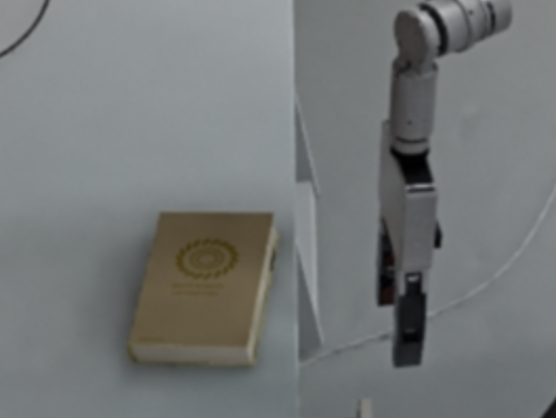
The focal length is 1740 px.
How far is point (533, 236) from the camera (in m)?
3.207
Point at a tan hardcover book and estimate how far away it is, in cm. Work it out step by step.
Location: (202, 257)
Endpoints: (145, 276), (266, 299)
Size in the image = √((266 - 145)² + (299 - 276)²) = 123 px
Real size ≈ 16.0 cm
Depth = focal length · real size / size in the image = 1740 · 16.0 / 123 = 226.3 cm
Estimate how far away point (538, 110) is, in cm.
340.8
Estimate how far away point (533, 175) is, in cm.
330.1
